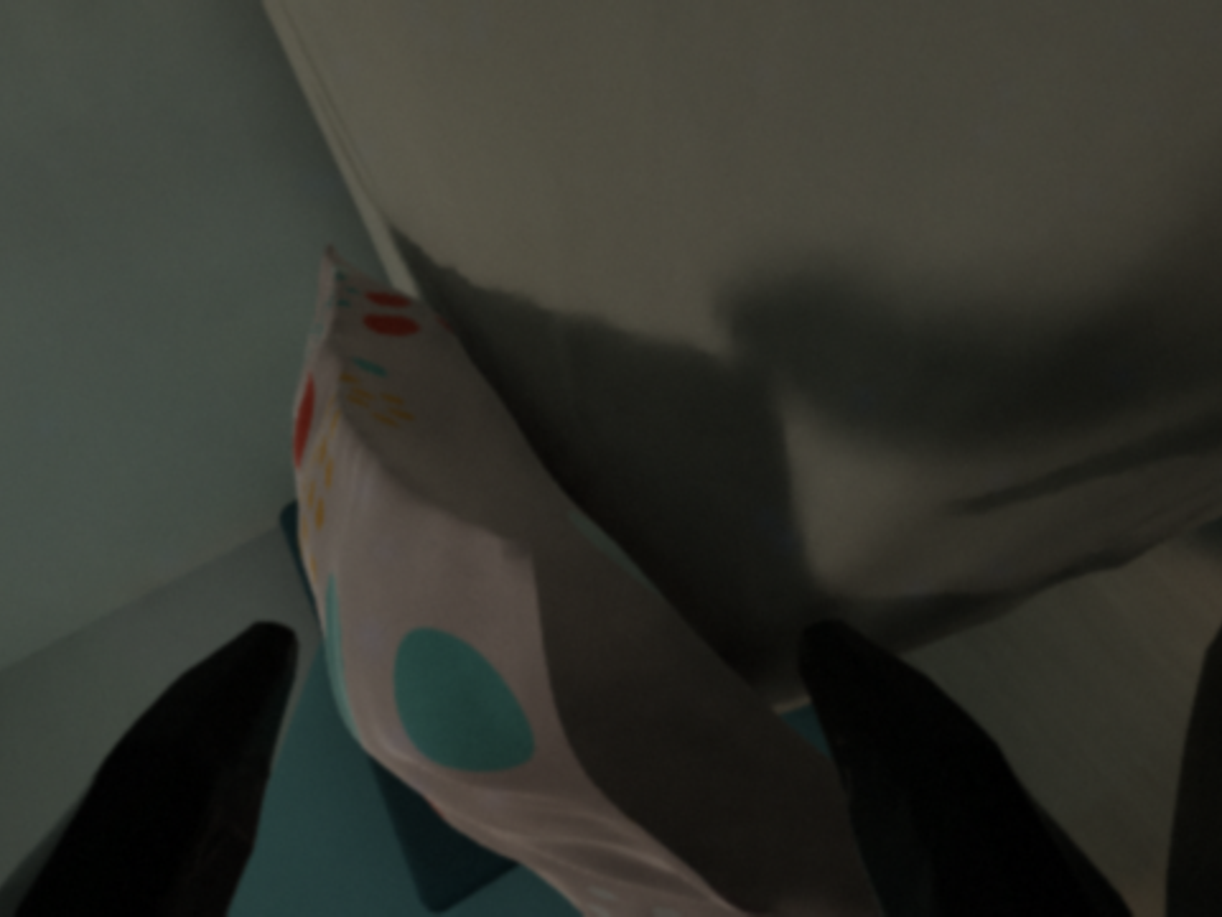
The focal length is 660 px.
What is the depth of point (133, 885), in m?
0.06
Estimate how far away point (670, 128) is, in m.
0.11
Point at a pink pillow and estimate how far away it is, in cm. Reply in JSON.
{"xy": [678, 796], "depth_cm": 17.0}
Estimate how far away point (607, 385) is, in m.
0.22
